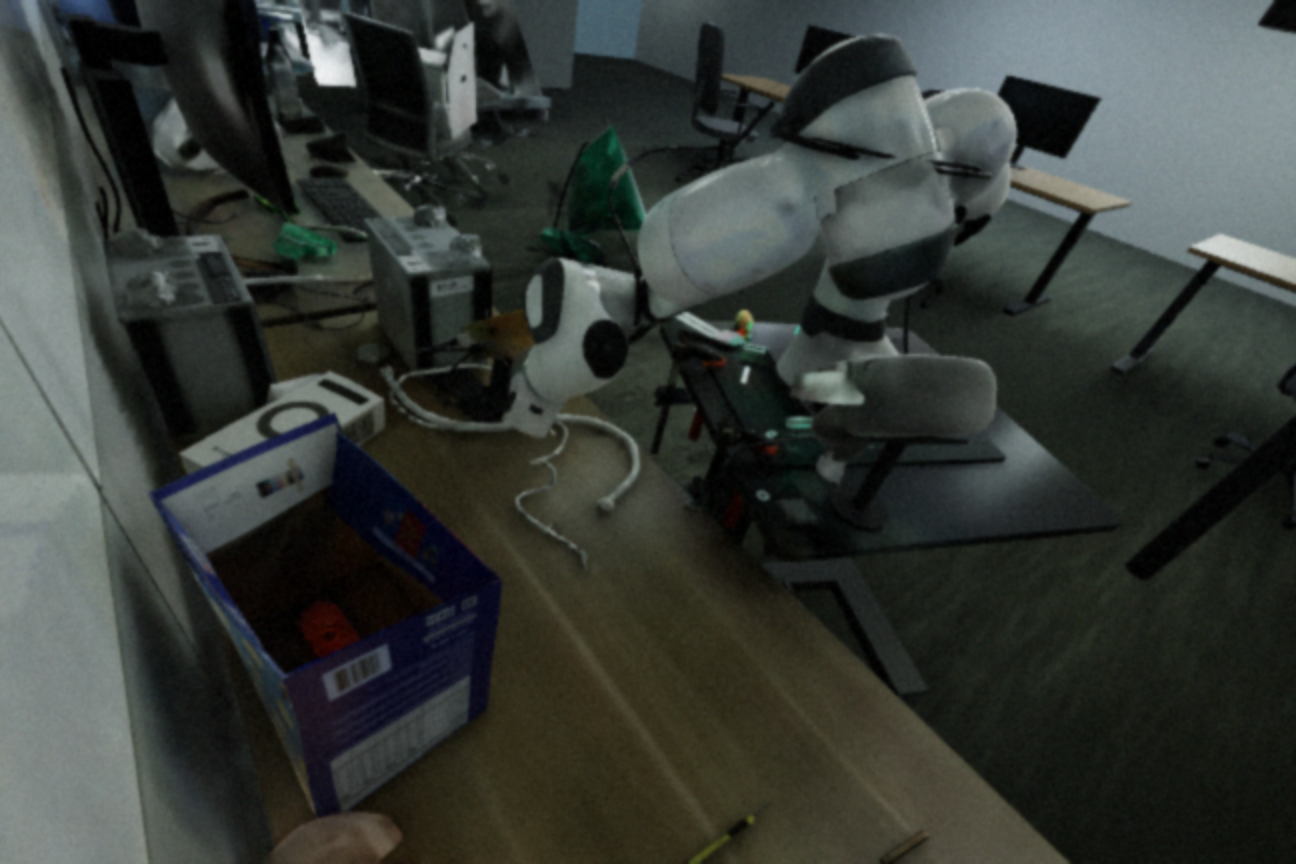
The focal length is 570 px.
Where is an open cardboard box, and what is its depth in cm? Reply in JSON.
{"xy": [339, 735], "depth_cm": 44.4}
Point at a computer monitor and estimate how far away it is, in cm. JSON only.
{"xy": [175, 33], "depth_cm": 94.3}
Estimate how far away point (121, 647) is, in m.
0.372
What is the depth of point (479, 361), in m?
1.062
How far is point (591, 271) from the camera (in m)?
0.735
